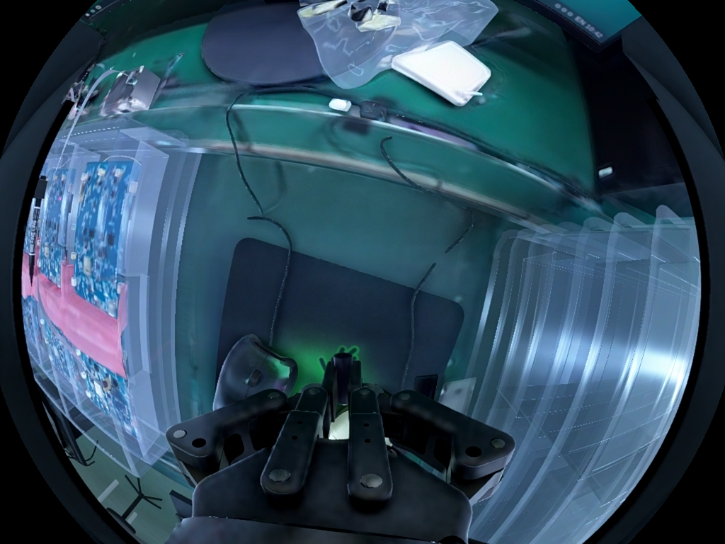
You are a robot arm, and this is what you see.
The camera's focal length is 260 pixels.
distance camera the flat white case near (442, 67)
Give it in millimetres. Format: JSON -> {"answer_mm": 169}
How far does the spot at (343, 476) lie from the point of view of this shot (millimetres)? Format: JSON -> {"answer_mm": 63}
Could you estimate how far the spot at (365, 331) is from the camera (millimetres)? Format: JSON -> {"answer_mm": 210}
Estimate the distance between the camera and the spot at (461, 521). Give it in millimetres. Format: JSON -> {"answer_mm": 42}
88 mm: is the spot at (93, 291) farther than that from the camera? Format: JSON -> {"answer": true}
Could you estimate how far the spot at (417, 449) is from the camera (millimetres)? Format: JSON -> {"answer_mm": 97}
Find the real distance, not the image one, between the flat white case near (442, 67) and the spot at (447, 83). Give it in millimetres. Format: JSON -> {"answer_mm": 18}
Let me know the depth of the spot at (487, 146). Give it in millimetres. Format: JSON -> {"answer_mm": 191}
